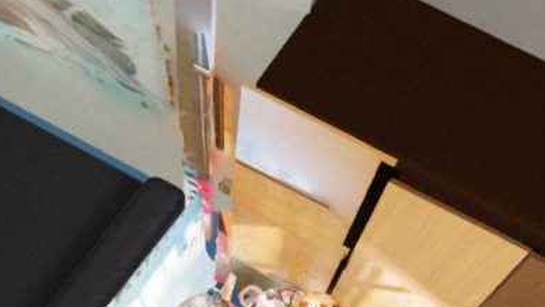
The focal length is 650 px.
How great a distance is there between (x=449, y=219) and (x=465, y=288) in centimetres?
27.7

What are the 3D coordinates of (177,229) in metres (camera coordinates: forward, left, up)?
(2.030, 0.293, -0.235)

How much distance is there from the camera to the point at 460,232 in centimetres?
134.5

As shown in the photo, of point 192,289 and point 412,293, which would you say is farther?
point 192,289

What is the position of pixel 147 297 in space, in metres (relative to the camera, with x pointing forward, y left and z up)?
(2.051, 0.390, -0.453)

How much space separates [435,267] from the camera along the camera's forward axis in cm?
151.0

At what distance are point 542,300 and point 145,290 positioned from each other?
1163mm

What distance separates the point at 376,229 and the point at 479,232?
27.2 cm

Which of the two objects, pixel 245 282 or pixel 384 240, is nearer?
pixel 384 240

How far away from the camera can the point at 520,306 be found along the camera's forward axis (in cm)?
143.8

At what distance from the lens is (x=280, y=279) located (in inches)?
83.84

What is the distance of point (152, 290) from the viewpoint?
205.8 cm

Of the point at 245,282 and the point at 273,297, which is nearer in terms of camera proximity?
the point at 273,297

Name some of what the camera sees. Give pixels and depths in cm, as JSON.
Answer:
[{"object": "wooden cabinet door", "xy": [405, 253], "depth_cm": 152.8}]

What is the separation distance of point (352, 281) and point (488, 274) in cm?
47.0

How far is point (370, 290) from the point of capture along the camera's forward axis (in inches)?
70.47

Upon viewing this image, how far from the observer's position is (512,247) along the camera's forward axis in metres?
1.294

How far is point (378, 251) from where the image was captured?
158.8 cm
